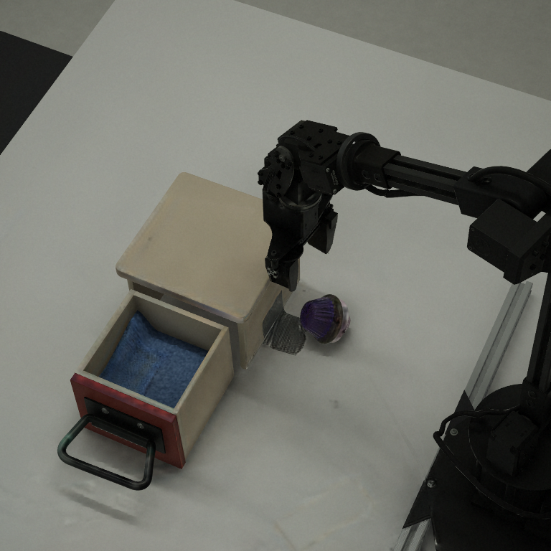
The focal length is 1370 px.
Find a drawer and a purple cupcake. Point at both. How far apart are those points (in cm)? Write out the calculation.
Drawer: pixel (187, 423), depth ≈ 133.9 cm
Purple cupcake: pixel (327, 314), depth ≈ 142.0 cm
Gap in the image plane ≈ 17.5 cm
Depth gap = 142.0 - 133.9 = 8.1 cm
Total distance = √(gap in the image plane² + depth gap²) = √(17.5² + 8.1²) = 19.3 cm
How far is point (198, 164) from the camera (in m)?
1.614
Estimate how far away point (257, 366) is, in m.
1.437
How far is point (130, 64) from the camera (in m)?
1.721
